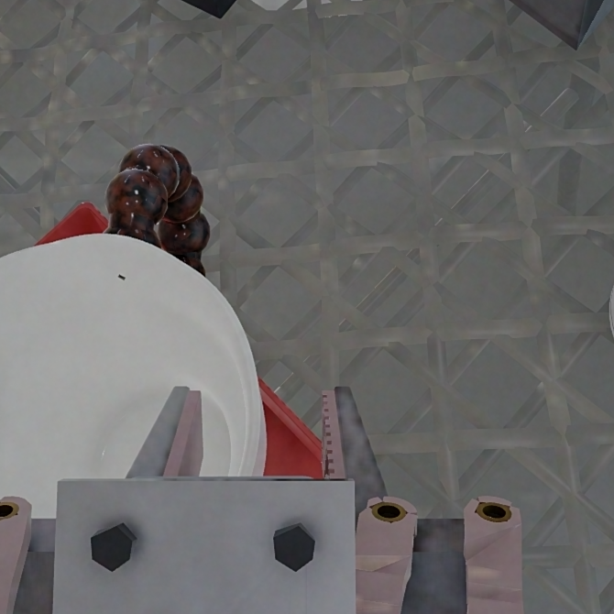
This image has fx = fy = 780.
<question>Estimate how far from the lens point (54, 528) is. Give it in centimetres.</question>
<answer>Looks like 13.9 cm.</answer>
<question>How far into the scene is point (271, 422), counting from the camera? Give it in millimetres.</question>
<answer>Estimated at 291 mm.</answer>
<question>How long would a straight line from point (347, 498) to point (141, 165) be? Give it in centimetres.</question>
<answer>My estimate is 18.5 cm.</answer>
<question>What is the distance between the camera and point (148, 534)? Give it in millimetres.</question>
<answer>It's 70 mm away.</answer>
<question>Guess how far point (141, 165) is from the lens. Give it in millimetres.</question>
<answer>It's 237 mm away.</answer>
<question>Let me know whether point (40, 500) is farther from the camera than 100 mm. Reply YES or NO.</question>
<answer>YES.</answer>
